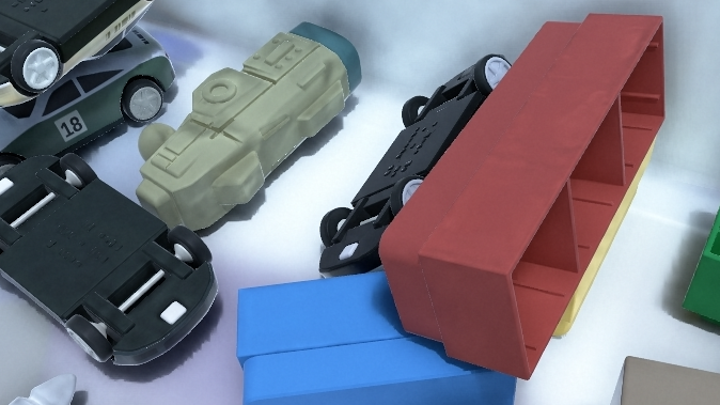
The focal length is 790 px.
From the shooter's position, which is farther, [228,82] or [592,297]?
[228,82]

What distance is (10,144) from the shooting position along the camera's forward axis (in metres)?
0.177

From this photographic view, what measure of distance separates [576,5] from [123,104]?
10.6 centimetres

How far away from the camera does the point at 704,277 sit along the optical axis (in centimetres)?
13.4

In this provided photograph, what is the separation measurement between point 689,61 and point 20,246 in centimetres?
13.5

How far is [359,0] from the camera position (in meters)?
0.183

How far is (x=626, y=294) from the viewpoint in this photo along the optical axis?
15.1 cm

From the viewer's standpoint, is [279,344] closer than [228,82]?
Yes

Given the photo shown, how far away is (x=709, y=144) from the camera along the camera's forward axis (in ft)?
0.528

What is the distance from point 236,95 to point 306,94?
0.050ft

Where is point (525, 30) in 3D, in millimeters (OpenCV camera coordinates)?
(35, -36, 166)

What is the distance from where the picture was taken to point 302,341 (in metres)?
0.126

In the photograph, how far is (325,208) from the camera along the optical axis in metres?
0.173

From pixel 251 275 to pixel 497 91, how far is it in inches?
2.53

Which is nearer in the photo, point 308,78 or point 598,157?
point 598,157

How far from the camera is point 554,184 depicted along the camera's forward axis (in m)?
0.110

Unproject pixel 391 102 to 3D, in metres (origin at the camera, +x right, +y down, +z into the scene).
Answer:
(0.008, -0.025, 0.195)
